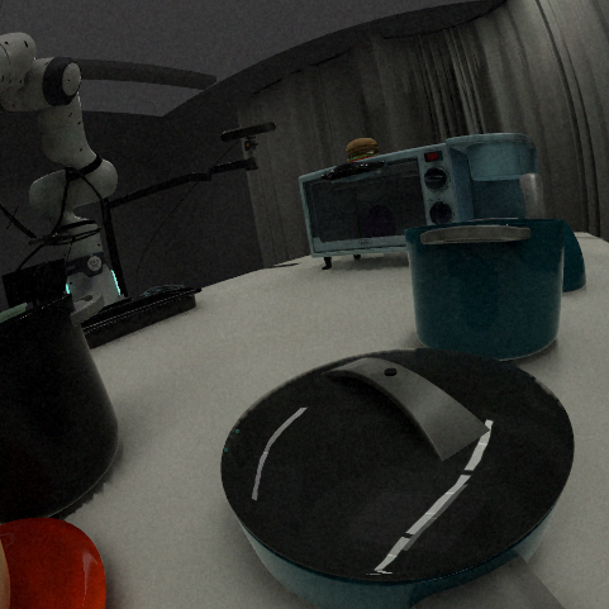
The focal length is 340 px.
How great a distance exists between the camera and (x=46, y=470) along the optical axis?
98 mm

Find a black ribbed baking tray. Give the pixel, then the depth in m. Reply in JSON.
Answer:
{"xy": [156, 309], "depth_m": 0.475}

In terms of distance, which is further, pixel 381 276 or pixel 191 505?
pixel 381 276

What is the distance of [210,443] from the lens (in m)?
0.154

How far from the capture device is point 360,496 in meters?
0.063

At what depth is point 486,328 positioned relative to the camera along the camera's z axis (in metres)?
0.170

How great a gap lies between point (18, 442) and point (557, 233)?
283 mm

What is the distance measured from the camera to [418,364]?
116 mm

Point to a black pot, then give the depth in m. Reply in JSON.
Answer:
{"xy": [4, 401], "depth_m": 0.089}

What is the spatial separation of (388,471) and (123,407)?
0.208m

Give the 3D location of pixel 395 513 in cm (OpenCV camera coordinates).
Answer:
(1.8, 4.2, 5.7)

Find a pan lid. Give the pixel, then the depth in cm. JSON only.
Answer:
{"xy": [291, 464], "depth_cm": 7.9}

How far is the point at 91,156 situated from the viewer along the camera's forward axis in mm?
671

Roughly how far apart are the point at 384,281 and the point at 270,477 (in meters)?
0.422

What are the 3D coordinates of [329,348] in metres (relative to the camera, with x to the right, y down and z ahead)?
(0.019, 0.034, 0.255)

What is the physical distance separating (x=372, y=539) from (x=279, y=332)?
27.0 cm

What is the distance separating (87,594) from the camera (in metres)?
0.056

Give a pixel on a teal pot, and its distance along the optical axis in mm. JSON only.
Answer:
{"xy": [462, 281], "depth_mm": 172}

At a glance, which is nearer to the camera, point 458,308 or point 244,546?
point 244,546

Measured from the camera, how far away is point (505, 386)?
0.293 feet

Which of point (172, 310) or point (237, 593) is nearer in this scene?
point (237, 593)
